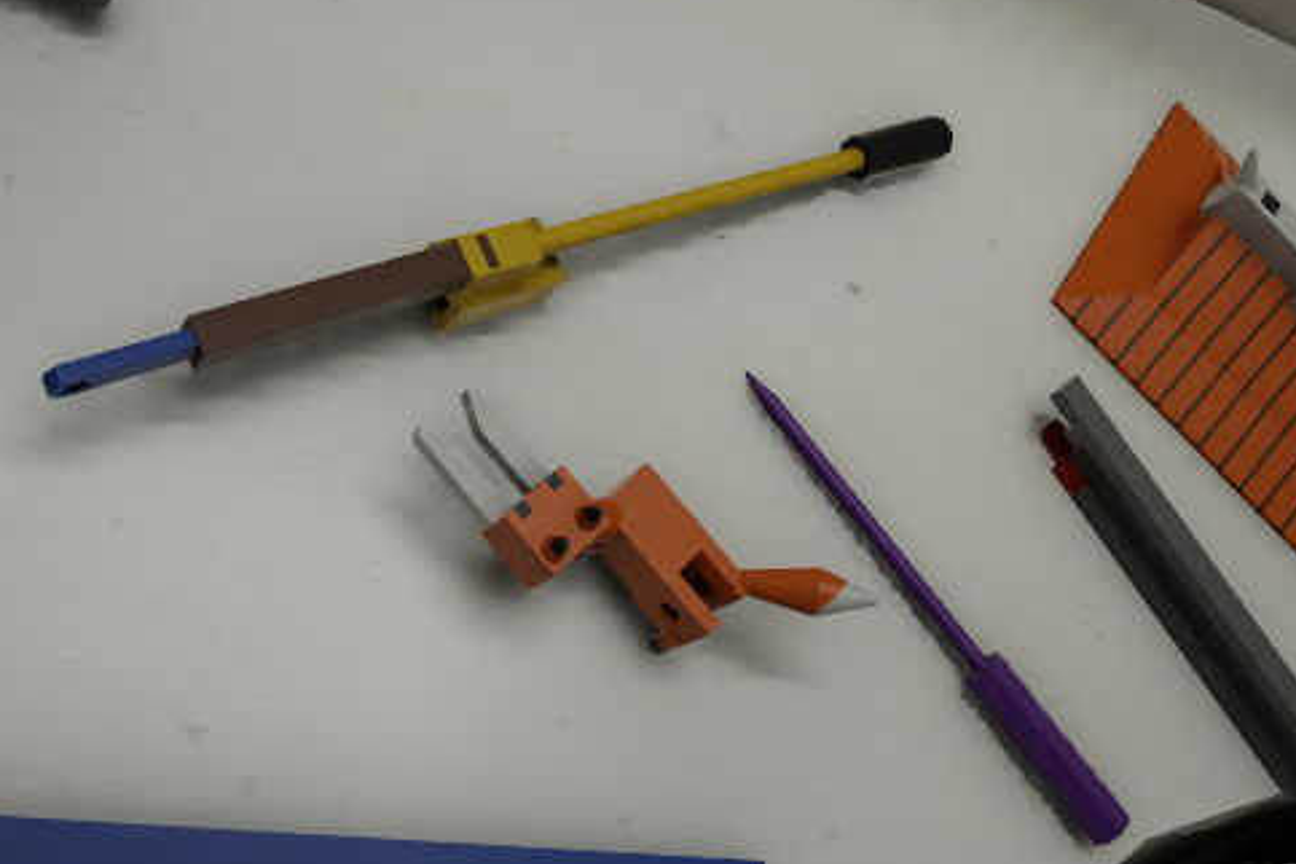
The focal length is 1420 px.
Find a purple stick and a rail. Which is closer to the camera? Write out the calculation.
Purple stick: at (1085, 798), depth ≈ 44.9 cm
Rail: at (1179, 578), depth ≈ 50.9 cm
Comparison: 44.9 < 50.9
Closer: purple stick
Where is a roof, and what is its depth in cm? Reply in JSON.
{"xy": [1283, 328], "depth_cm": 57.4}
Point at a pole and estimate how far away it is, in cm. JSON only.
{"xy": [521, 250], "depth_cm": 40.9}
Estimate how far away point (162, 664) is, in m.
0.35
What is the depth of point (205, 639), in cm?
35.4
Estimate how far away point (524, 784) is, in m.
0.38
